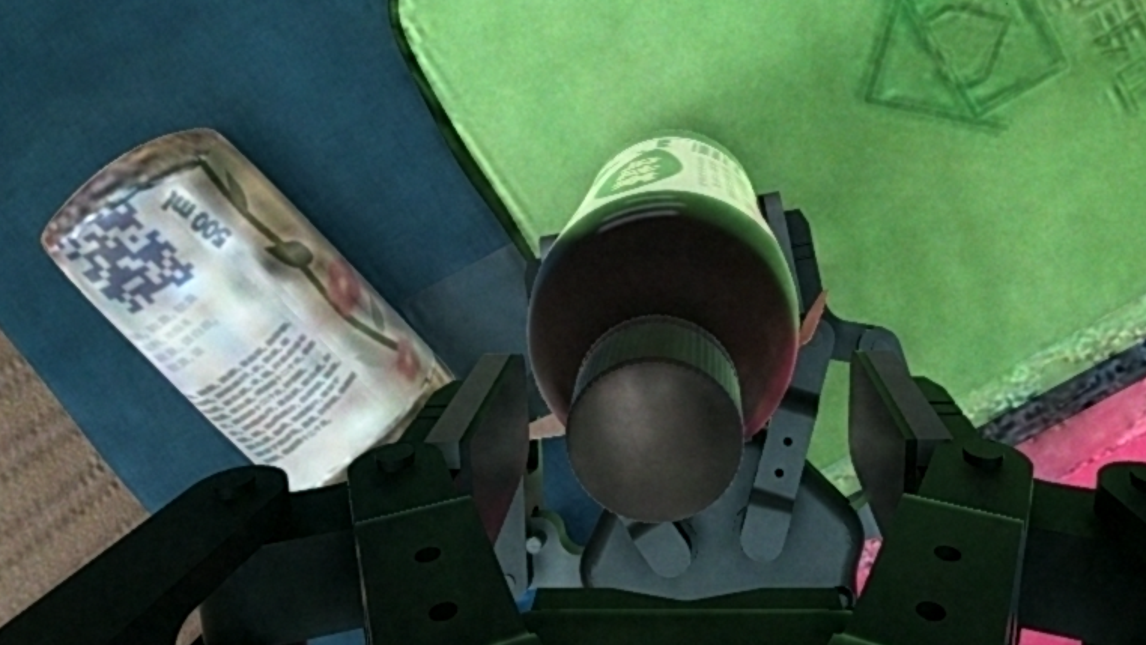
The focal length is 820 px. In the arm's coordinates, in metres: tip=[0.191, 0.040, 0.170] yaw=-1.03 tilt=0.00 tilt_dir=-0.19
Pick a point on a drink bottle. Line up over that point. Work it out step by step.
Drink bottle: at (218, 265)
Spot straight below the gripper: (686, 210)
Offset right in the picture ≈ -0.157 m
Offset up in the picture ≈ -0.005 m
Picture right, in the arm's axes = (cos(yaw), sin(yaw)) = (cos(-1.03), sin(-1.03)) = (0.515, -0.857)
Picture up, in the arm's axes = (-sin(yaw), cos(yaw)) = (0.857, 0.515)
Move = offset right * picture right + offset up * picture up = -0.157 * (0.515, -0.857) + (-0.005) * (0.857, 0.515) = (-0.085, 0.132) m
Goal = tip + move = (0.191, 0.040) + (-0.085, 0.132) = (0.106, 0.172) m
Length of the move = sqrt((-0.085)^2 + 0.132^2) = 0.157 m
Lined up already (within 0.02 m)? 0.157 >= 0.02, so no
